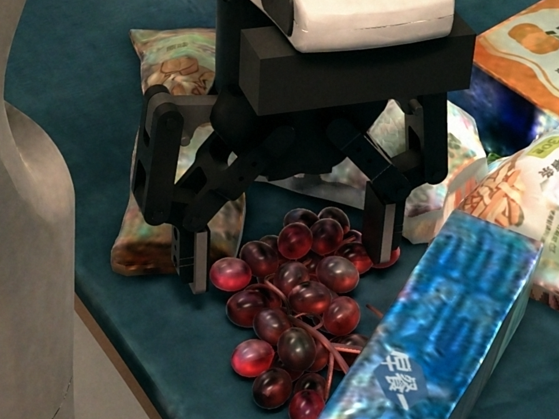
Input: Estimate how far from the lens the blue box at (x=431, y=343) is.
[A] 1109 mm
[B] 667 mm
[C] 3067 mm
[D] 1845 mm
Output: B
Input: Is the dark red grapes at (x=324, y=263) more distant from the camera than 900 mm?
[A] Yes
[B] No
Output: B
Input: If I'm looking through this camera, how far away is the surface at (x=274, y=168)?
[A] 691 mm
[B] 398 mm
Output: A
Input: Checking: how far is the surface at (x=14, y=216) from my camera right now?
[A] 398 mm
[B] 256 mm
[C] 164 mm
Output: A
